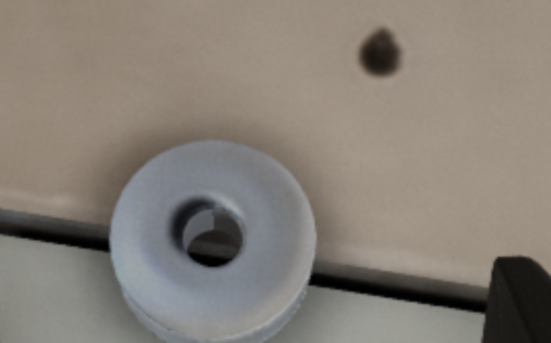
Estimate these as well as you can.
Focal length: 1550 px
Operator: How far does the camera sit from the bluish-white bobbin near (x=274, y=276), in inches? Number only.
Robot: 6.1
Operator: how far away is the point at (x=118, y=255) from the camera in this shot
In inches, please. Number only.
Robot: 6.1
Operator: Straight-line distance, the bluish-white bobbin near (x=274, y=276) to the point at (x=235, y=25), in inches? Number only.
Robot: 1.3
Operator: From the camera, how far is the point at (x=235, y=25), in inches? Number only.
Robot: 6.9
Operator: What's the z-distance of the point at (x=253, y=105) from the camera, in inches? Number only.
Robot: 6.8
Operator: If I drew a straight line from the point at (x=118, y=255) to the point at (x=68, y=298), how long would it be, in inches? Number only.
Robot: 0.4
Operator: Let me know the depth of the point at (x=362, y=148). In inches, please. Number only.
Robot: 6.8
